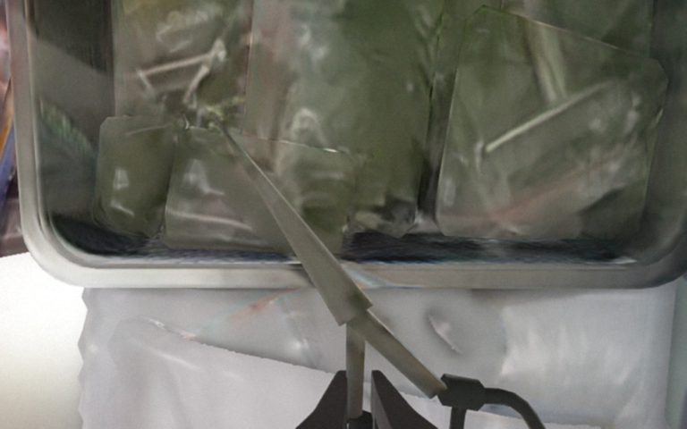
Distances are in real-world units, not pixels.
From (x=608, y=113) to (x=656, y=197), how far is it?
54 millimetres

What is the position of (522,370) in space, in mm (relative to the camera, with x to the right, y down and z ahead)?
(85, 74, 186)

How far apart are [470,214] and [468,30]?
7.9cm

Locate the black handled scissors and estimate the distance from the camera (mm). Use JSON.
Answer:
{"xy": [355, 307], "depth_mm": 118}

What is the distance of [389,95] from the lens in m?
0.175

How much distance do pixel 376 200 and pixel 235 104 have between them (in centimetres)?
8.6

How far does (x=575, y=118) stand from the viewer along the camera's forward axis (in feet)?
0.548

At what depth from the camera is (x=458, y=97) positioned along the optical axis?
17.0cm

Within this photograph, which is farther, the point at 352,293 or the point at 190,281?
the point at 190,281

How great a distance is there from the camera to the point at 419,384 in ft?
0.387

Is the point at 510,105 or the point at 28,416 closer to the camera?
the point at 510,105

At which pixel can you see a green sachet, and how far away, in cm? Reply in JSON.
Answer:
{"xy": [551, 147], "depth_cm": 17.2}

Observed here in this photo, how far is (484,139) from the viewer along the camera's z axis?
0.559 ft

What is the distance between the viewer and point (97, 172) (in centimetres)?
20.6

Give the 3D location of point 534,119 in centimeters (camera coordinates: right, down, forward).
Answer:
(8.1, -4.1, 16.7)

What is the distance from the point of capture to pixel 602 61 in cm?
16.0

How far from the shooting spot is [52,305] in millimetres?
232

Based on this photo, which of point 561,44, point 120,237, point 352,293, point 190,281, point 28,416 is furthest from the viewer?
point 28,416

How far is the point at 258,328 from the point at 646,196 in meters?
0.199
